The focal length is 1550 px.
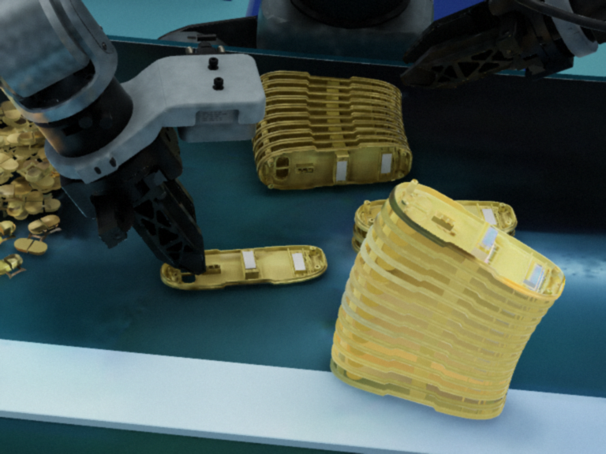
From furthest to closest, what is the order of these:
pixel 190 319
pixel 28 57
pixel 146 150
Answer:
1. pixel 190 319
2. pixel 146 150
3. pixel 28 57

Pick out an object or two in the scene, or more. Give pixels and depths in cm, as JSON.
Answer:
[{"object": "yellow tray", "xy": [347, 169], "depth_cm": 97.8}]

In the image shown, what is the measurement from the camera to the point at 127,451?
2.686 feet

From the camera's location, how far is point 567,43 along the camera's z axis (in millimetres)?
911

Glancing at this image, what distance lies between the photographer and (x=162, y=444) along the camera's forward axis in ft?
2.700

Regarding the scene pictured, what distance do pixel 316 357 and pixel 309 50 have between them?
0.353 m

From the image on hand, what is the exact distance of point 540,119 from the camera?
1.057 metres

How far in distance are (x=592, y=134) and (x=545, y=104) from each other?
0.143 ft

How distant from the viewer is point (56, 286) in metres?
0.908

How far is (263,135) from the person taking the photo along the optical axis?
0.986 meters

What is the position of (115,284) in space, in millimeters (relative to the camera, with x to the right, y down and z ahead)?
(-110, 34, 911)

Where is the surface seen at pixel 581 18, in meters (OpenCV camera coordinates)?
(0.155, -0.116, 0.862)

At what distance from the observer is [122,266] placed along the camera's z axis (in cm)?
92.4

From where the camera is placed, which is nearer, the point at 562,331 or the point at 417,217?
the point at 417,217

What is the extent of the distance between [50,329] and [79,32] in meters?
0.189

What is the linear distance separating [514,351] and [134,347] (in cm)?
21.6

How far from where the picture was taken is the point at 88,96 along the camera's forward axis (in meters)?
0.793

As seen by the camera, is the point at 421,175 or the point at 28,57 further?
the point at 421,175
